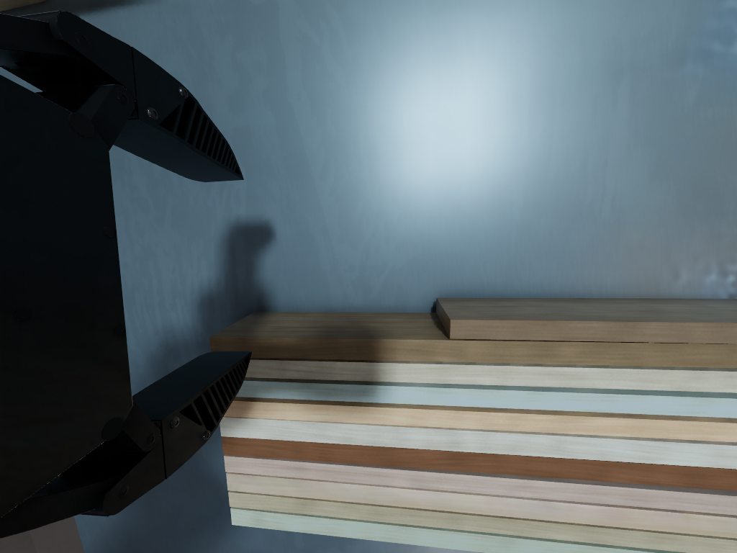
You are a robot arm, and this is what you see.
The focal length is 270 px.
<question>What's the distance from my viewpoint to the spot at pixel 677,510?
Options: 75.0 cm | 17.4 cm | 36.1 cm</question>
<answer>17.4 cm</answer>
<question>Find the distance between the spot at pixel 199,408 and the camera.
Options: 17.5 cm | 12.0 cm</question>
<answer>12.0 cm</answer>
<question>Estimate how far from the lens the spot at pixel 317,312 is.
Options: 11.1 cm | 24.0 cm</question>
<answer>24.0 cm</answer>
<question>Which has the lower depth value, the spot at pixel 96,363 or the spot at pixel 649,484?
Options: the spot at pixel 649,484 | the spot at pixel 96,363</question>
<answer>the spot at pixel 96,363</answer>
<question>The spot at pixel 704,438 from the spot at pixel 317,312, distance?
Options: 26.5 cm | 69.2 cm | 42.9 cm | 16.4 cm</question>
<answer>26.5 cm</answer>
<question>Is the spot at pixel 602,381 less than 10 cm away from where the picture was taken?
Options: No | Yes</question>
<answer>No</answer>
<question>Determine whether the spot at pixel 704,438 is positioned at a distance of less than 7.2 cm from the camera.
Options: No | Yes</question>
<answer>No</answer>
